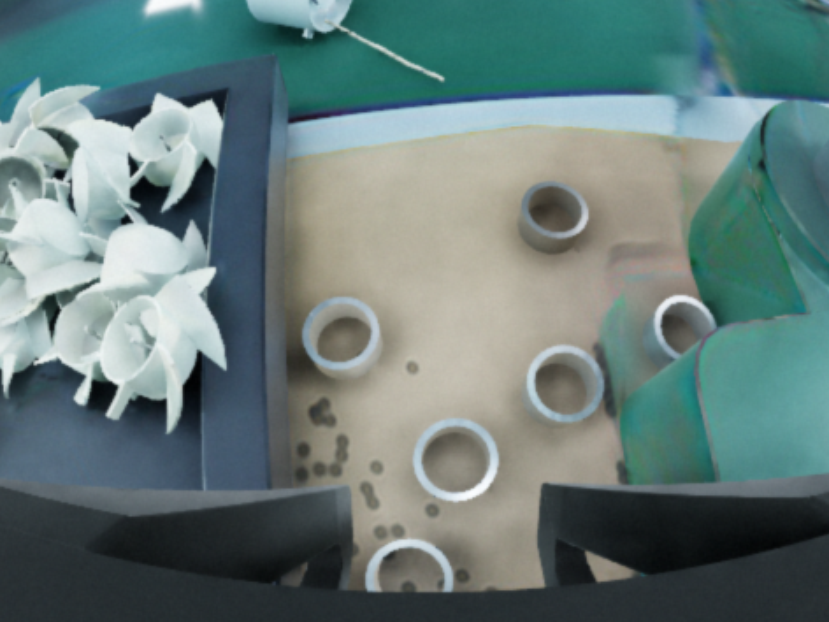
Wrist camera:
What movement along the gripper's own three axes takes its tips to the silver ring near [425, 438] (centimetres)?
Head 0.4 cm left, 0.2 cm up and 4.4 cm forward.
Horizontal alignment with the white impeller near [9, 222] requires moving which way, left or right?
Left!
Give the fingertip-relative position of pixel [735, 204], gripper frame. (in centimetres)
The move is 9.5 cm right, 7.0 cm up and 5.1 cm forward.
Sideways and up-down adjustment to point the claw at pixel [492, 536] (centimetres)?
1.5 cm right and 2.8 cm down to line up with pixel [492, 536].
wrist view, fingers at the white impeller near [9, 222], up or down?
It has to go up to point at the white impeller near [9, 222].
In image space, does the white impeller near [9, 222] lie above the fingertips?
Yes.
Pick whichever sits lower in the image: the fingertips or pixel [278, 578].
Pixel [278, 578] is lower in the image.
